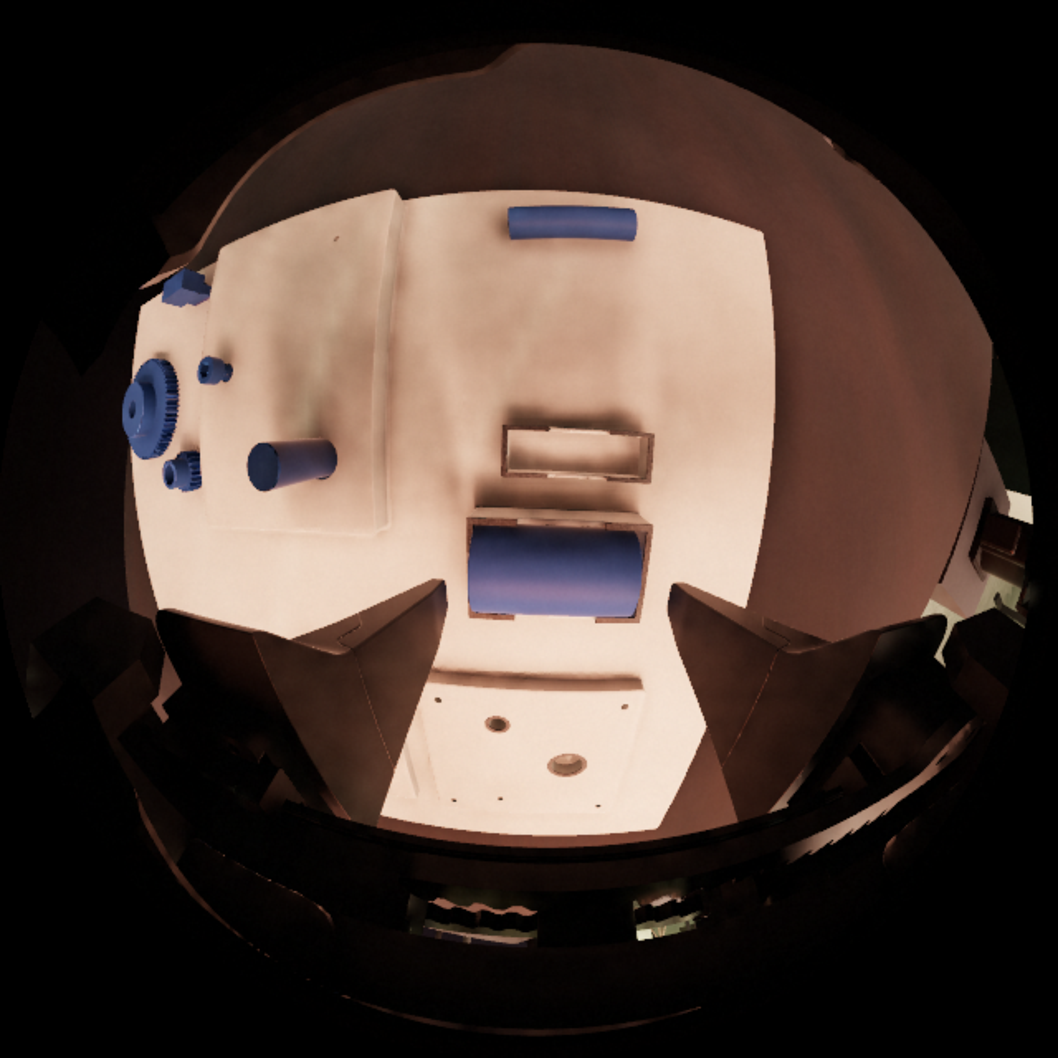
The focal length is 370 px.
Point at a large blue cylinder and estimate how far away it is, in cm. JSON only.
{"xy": [614, 579], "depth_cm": 11.6}
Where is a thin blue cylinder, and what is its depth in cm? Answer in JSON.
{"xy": [526, 220], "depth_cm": 10.3}
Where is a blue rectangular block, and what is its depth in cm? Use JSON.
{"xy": [192, 286], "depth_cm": 10.0}
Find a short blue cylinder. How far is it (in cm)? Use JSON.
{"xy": [265, 462], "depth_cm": 9.3}
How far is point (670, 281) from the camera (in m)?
0.12
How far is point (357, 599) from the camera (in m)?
0.16
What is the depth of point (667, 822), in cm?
21.0
